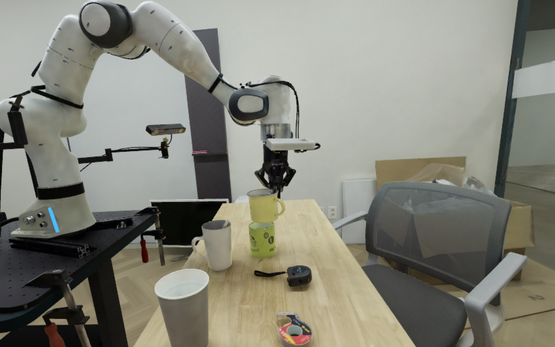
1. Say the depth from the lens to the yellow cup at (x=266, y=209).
770 mm
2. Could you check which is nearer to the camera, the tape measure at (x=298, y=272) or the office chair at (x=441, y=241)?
the tape measure
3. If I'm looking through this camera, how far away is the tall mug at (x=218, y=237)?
718 mm
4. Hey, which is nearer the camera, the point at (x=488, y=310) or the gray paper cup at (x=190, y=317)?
the gray paper cup at (x=190, y=317)
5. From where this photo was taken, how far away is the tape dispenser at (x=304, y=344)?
453 mm
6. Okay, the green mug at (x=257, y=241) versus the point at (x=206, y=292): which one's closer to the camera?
the point at (x=206, y=292)
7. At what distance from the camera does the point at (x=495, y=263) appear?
844 mm
